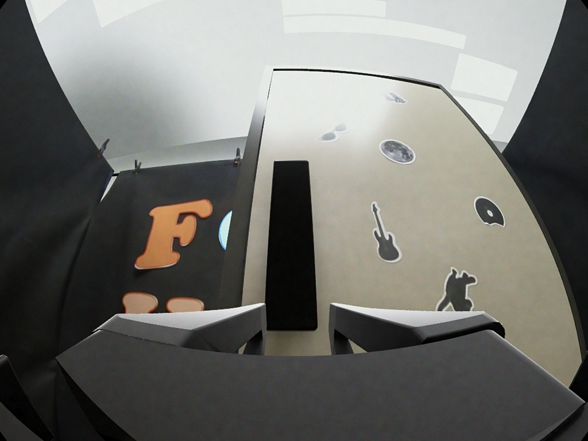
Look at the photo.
Point the gripper at the surface at [291, 165]: going by the camera picture, up or down?
=> up
The surface at [317, 147] relative to the end effector axis, up/down, as seen from the wrist camera?
=> 4.3 inches up
Where does the surface at [498, 157] sit laterally compared with the fingertips?
=> 12.7 inches to the right
Q: lateral offset of the surface at [317, 147] from the end effector's fingertips.
=> 1.0 inches to the right
would 4.2 inches of forward travel leave the gripper short of the surface at [498, 157]
Yes or no?
=> yes
Tell me how much farther the gripper must advance to line up with the surface at [317, 147].
=> 7.2 inches
With 6 inches more along my pointing direction, would I still be short of the surface at [291, 165]? Yes or no?
=> no
